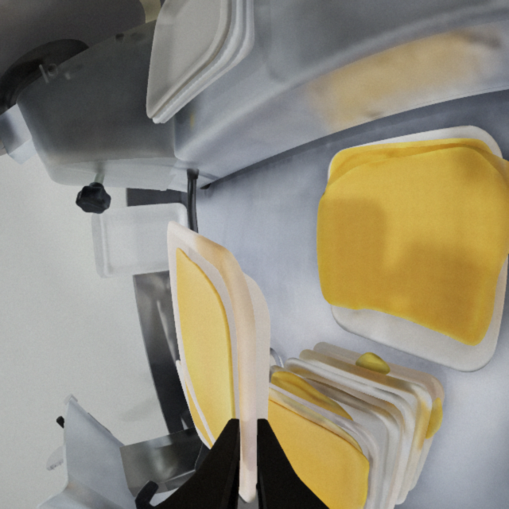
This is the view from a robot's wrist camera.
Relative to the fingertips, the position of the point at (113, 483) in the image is lower.
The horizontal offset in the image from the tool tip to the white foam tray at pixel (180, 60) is 0.054m to the left.
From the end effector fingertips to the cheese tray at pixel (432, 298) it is 0.127m.
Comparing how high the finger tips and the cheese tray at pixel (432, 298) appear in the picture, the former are lower.
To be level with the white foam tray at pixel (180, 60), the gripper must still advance 0.121m.
